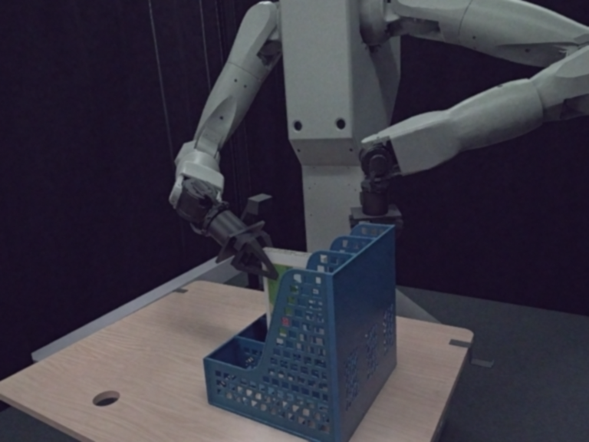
Judge whether the point at column 61, row 324 lies more than 1.2 metres away from the camera.
1. Yes 2. No
1. Yes
What's the camera's distance to the point at column 489, row 164?
1. 1.66 metres 2. 2.38 metres 3. 3.43 metres
2. 2.38 metres
Range to the point at column 86, row 334?
1. 2.17 metres 2. 3.59 metres
1. 2.17 metres
What distance is there between the point at column 86, row 334 and the point at column 61, row 324?
1. 0.13 metres 2. 0.24 metres
1. 0.13 metres
